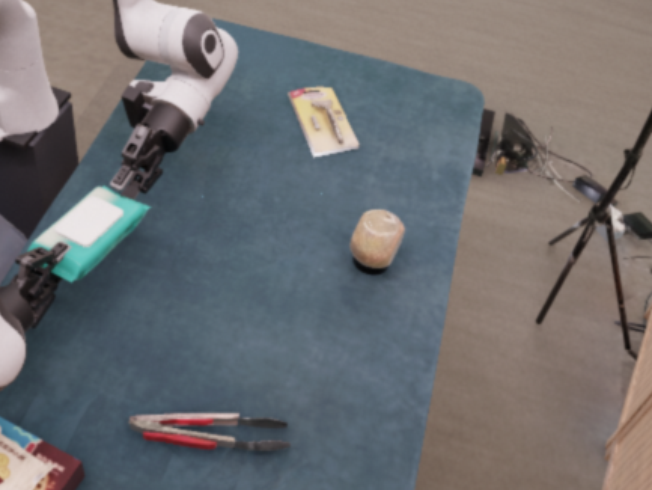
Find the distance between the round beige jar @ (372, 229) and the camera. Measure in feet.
5 ft

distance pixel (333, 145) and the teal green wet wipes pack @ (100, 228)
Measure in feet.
2 ft

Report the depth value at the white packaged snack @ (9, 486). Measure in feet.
3 ft

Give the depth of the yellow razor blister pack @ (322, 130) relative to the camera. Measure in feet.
5 ft

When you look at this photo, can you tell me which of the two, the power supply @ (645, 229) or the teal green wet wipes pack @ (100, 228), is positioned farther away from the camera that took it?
The power supply

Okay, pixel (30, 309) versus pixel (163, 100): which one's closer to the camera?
Pixel (30, 309)

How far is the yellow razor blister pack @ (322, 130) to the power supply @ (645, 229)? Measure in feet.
5 ft

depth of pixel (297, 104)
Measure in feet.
6 ft

